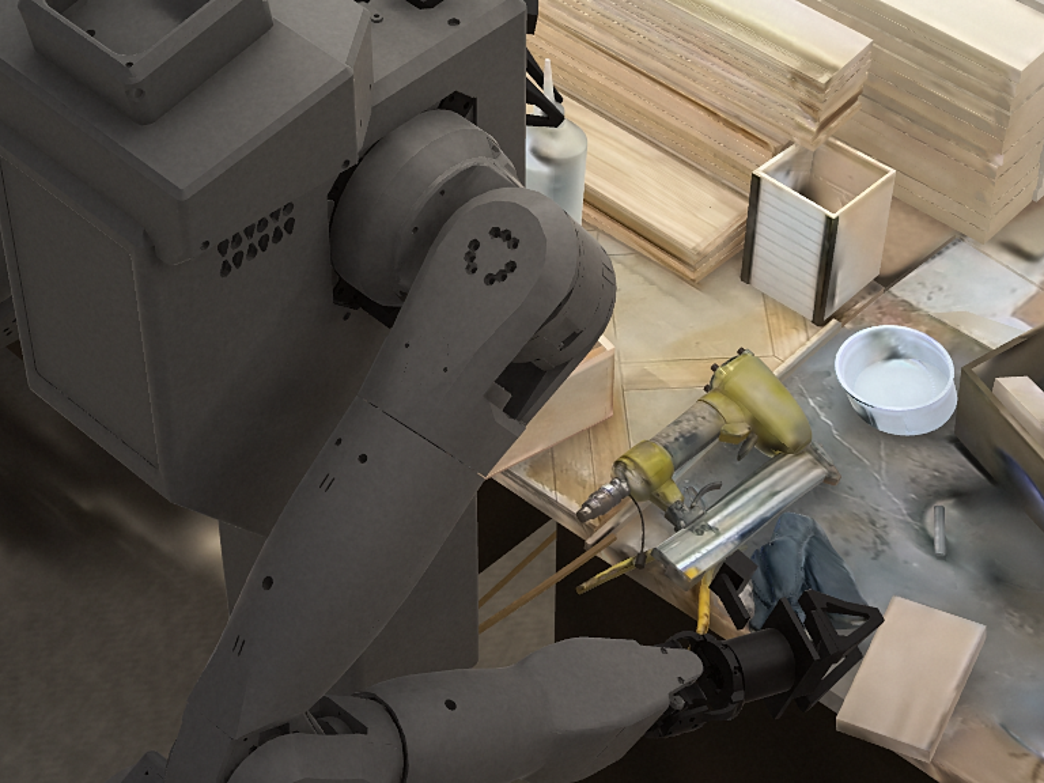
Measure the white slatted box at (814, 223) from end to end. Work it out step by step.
True size ≈ 18.7 cm
Opposite edges: (800, 315), (829, 137)
Size in pixels = √((829 − 800)² + (315 − 137)²) = 180 px
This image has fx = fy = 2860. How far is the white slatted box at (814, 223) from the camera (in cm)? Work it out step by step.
Distance from the camera = focal length × true size ÷ size in pixels = 2860 × 18.7 ÷ 180 = 297.1 cm
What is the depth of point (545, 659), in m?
2.335
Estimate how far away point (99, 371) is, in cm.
215.5
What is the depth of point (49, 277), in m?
2.130
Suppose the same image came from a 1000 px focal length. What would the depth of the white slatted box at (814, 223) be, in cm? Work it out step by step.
Distance from the camera = focal length × true size ÷ size in pixels = 1000 × 18.7 ÷ 180 = 103.9 cm
